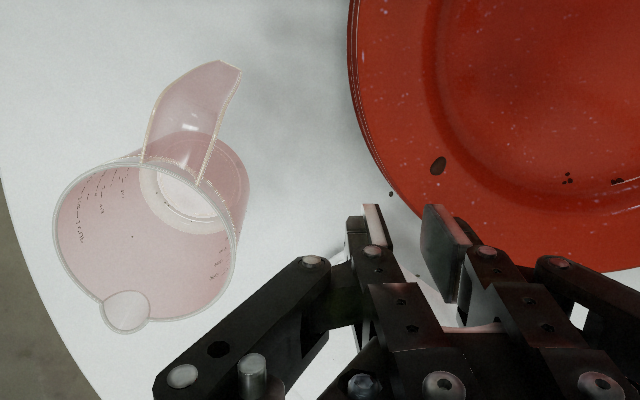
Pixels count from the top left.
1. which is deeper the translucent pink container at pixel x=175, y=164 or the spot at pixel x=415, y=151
spot at pixel x=415, y=151
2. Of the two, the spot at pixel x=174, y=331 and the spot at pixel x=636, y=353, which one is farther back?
spot at pixel x=174, y=331
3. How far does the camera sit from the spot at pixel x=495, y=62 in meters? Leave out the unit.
0.225
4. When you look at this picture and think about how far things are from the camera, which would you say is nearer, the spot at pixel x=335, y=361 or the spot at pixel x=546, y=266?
spot at pixel x=546, y=266
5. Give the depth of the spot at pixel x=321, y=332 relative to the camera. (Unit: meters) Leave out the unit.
0.120
